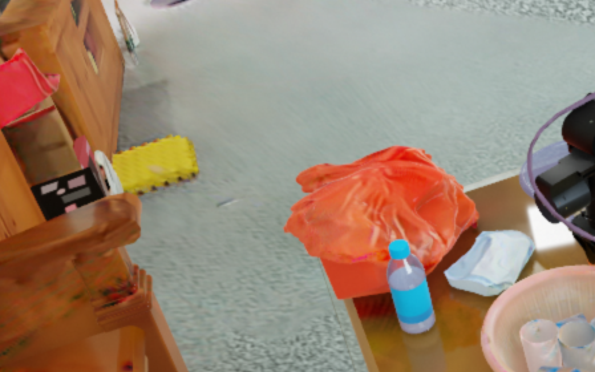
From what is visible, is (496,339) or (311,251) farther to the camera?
(311,251)

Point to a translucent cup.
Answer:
(533, 342)

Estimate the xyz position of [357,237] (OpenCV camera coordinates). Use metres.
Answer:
(0.095, 0.080, 1.284)

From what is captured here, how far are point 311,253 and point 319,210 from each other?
74mm

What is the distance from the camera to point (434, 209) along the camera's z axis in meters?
1.32

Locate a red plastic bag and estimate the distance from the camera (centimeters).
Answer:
(380, 191), 133.1 centimeters

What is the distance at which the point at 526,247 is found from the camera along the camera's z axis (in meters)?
1.35

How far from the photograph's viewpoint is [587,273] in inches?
45.07

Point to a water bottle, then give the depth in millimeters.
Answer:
(409, 310), 1254 millimeters

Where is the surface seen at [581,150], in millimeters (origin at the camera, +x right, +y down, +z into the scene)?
(412, -50, 1156)

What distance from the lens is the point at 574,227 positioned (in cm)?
107.8

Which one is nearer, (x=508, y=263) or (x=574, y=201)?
(x=574, y=201)

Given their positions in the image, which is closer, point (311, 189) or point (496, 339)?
point (496, 339)

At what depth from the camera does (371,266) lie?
1301mm

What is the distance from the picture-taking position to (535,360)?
3.608ft

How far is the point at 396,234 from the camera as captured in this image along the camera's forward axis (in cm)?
129.4

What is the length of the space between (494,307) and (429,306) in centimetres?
15.2

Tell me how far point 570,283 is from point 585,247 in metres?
0.14

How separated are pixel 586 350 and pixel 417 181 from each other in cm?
39.3

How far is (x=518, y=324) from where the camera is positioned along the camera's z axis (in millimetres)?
1156
